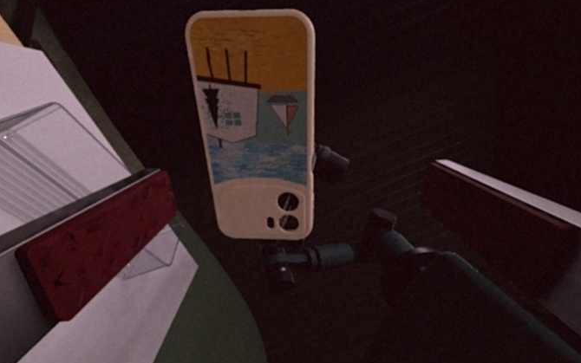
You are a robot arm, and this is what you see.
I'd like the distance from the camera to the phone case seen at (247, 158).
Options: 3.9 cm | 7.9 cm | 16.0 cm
16.0 cm

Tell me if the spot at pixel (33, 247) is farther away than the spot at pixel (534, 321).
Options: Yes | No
No

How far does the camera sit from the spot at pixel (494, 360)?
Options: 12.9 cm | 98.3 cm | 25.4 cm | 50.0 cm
25.4 cm

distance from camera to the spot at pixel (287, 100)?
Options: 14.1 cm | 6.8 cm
14.1 cm

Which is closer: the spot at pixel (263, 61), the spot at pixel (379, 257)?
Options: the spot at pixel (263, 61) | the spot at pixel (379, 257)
the spot at pixel (263, 61)

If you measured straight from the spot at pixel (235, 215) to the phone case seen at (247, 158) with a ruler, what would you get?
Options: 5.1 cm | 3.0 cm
5.1 cm

